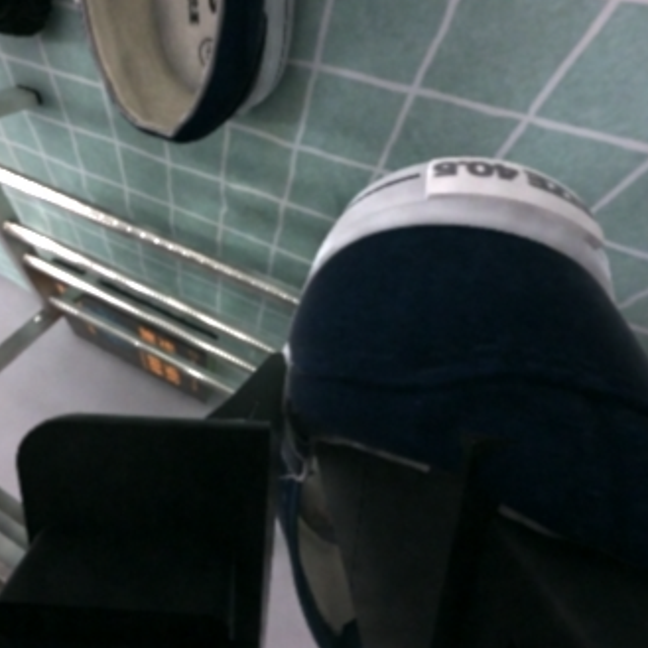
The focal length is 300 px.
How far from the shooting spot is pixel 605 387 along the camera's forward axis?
0.05m

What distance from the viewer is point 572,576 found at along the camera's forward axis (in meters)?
0.04

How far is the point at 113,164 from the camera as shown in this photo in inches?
7.46

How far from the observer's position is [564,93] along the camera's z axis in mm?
133

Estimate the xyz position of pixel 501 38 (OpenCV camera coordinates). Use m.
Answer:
(0.062, -0.112, 0.120)

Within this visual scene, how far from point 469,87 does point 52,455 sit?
180 mm

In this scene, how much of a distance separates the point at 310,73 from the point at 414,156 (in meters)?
0.07

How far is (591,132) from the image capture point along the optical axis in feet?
0.47

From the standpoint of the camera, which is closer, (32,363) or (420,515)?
(420,515)

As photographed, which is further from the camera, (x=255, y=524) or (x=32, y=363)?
(x=32, y=363)

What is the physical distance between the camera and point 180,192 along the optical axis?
19.9cm

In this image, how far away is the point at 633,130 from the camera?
0.463ft

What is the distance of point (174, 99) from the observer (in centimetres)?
11.7

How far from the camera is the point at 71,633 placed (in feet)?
0.10

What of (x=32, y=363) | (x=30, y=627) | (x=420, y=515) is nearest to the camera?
(x=30, y=627)

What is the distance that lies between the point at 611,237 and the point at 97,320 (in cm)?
37.0

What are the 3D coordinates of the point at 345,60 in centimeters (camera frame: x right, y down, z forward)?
(0.6, -12.4, 12.7)

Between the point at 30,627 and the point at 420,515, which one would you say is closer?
the point at 30,627

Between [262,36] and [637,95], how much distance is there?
13.9cm

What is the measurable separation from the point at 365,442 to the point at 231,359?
0.19 metres

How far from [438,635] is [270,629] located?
1.491 feet

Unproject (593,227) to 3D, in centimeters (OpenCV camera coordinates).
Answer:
(4.7, -2.1, 7.1)

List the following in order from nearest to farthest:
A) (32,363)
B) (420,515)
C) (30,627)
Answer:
(30,627) < (420,515) < (32,363)
